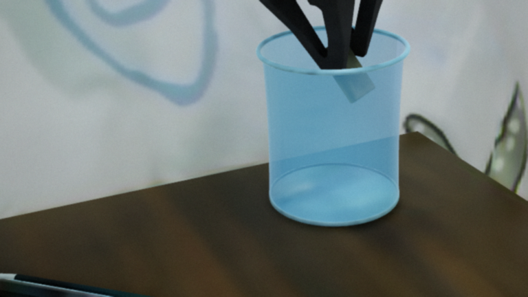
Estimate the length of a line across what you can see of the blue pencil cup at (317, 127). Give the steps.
Physical size: about 7.6 cm
Edge pixels: (268, 129), (399, 126)
Apparent size = sqrt((399 - 268)^2 + (129 - 126)^2) = 131 px
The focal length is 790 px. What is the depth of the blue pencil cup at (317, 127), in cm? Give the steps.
Distance = focal length * physical size / apparent size = 790 * 7.6 / 131 = 45.8 cm
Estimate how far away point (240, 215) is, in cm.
47.4
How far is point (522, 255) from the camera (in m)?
0.423
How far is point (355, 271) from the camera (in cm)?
41.4
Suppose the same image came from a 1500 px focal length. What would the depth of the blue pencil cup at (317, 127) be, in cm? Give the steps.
Distance = focal length * physical size / apparent size = 1500 * 7.6 / 131 = 87.0 cm
